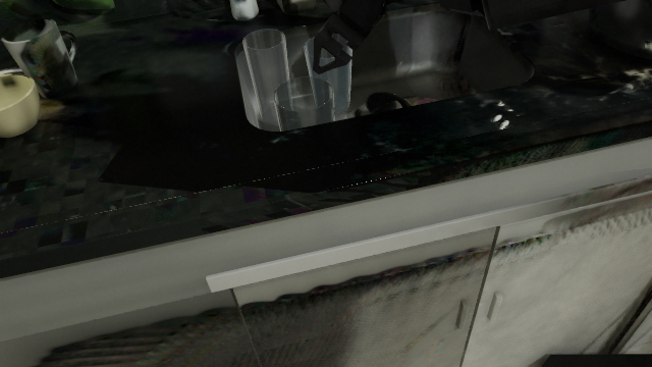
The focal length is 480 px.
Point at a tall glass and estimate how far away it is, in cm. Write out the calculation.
Pixel: (263, 73)
Edge pixels: (252, 80), (289, 71)
Apparent size = √((289 − 252)² + (80 − 71)²) = 38 px
Physical size ≈ 6.7 cm
Distance = focal length × physical size / apparent size = 480 × 6.7 / 38 = 84.6 cm
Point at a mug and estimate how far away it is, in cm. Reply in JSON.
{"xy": [33, 45], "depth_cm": 70.7}
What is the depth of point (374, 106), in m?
0.90
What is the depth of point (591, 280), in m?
0.96
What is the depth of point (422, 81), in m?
0.99
